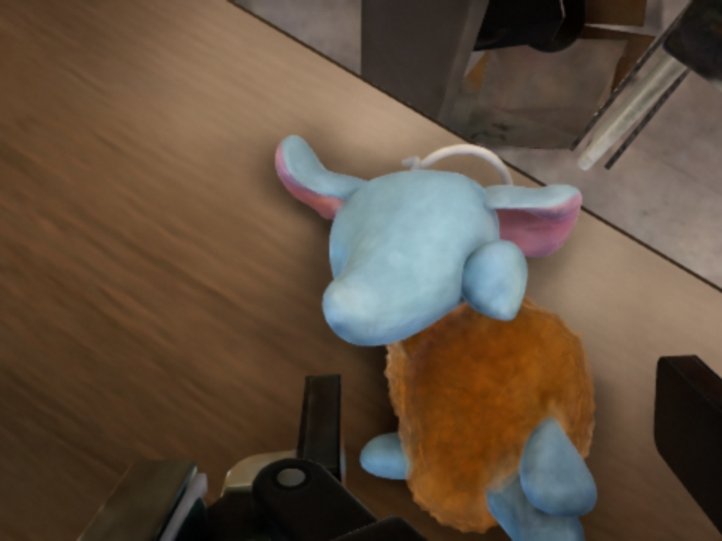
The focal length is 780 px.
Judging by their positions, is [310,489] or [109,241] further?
[109,241]

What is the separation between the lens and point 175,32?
0.199m

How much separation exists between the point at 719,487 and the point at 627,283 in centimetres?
6.3

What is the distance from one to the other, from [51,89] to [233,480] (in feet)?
0.392

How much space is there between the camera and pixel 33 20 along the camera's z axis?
7.82 inches

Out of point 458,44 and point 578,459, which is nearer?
point 578,459

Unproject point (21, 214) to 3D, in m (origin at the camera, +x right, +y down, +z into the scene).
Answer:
(-0.083, -0.014, 0.191)

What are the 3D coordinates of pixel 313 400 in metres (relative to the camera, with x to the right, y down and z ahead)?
(-0.009, 0.024, 0.147)

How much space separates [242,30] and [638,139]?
0.807 m

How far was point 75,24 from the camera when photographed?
0.652ft

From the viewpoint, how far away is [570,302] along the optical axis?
189mm

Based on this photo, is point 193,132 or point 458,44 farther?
point 458,44

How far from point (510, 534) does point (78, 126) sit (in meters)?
0.139

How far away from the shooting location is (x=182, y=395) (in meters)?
0.185

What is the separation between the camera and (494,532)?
18.1 centimetres

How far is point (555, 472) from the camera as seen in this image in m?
0.135

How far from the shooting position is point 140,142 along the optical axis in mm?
194

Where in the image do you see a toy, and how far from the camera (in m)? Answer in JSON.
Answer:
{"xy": [471, 325], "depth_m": 0.159}
